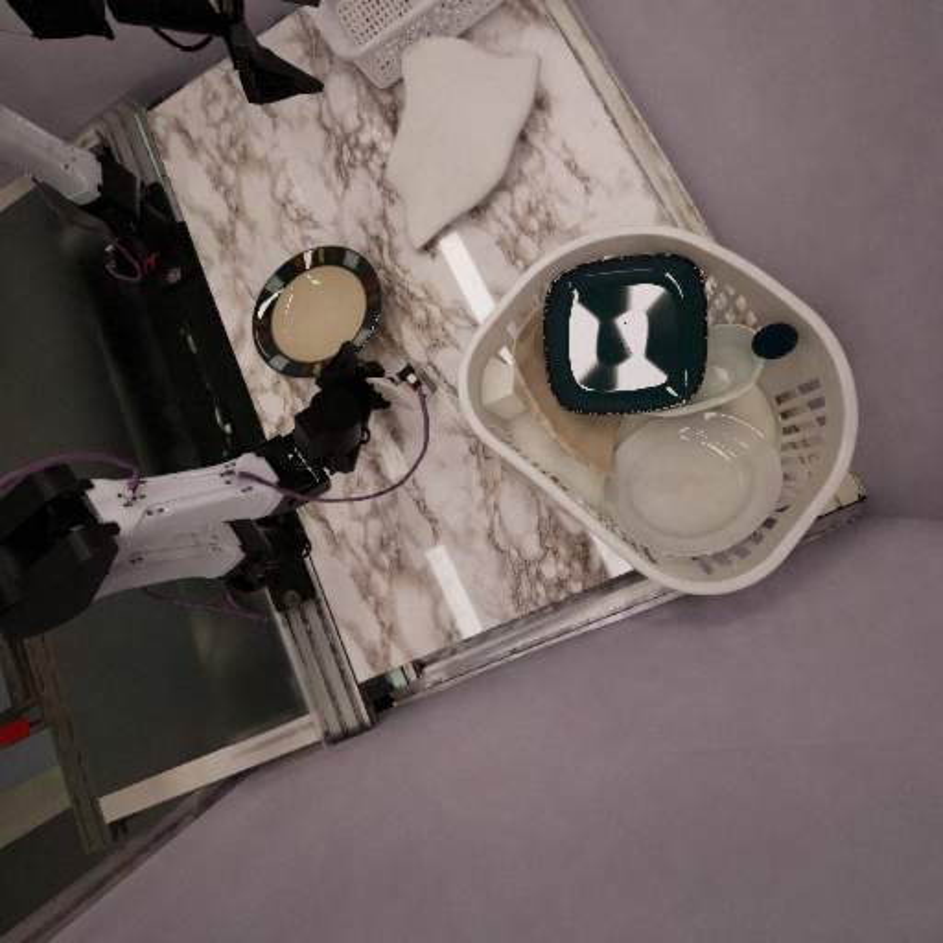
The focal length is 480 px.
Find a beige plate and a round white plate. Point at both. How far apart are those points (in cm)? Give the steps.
Beige plate: at (336, 279), depth ≈ 76.5 cm
Round white plate: at (728, 463), depth ≈ 61.0 cm
Difference in the image plane ≈ 61.2 cm
Depth difference = 76.5 − 61.0 = 15.5 cm
Total distance = √(difference in the image plane² + depth difference²) = √(61.2² + 15.5²) = 63.1 cm
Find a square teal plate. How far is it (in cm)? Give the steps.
Location: (612, 308)
Edge pixels: (543, 334), (706, 334)
Size in the image = 706 − 543 = 163 px
True size ≈ 19.0 cm
Depth = focal length × true size ÷ size in the image = 480 × 19.0 ÷ 163 = 56.0 cm
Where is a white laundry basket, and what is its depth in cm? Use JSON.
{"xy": [759, 407], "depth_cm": 64.6}
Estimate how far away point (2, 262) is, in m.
0.957
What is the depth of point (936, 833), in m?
0.201
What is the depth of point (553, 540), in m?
0.699
